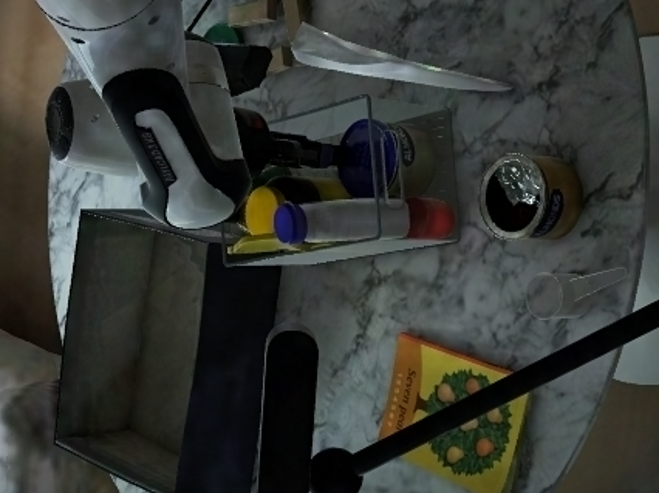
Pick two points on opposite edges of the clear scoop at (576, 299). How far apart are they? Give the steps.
Actual size ≈ 4.2 cm
Endpoints: (575, 273), (578, 316)
Apparent size = sqrt((578 - 575)^2 + (316 - 273)^2) = 43 px
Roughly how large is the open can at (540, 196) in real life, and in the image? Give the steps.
Actual size ≈ 10.4 cm
Endpoints: (478, 194), (583, 199)
Apparent size = sqrt((583 - 478)^2 + (199 - 194)^2) = 105 px
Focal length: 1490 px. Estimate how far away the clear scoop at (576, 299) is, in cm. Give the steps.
Depth = focal length * actual size / apparent size = 1490 * 4.2 / 43 = 145.5 cm
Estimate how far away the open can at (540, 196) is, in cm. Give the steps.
Depth = focal length * actual size / apparent size = 1490 * 10.4 / 105 = 147.6 cm
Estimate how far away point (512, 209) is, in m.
1.50
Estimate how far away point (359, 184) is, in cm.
160.0
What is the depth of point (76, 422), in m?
1.96
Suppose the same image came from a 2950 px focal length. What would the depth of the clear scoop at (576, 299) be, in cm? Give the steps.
Depth = focal length * actual size / apparent size = 2950 * 4.2 / 43 = 288.1 cm
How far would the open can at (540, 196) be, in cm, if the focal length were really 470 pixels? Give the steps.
Depth = focal length * actual size / apparent size = 470 * 10.4 / 105 = 46.6 cm
